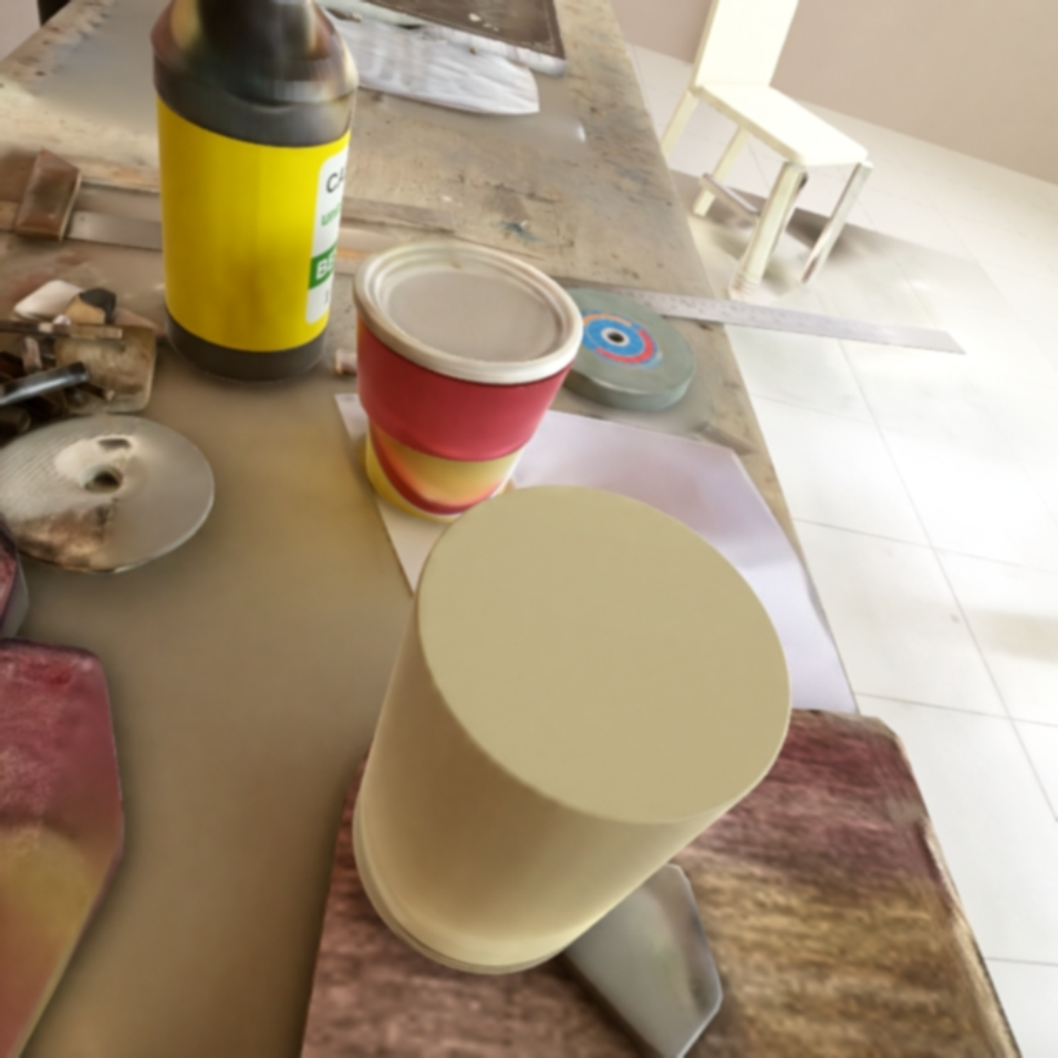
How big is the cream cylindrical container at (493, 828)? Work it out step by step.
Real span ~ 15.4 cm
Opposite edges: (356, 863), (721, 554)
Span in the image = sqrt((721 - 356)**2 + (863 - 554)**2) = 478 px
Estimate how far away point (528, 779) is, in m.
0.177
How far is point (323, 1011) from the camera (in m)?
0.269
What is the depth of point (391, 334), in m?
0.353
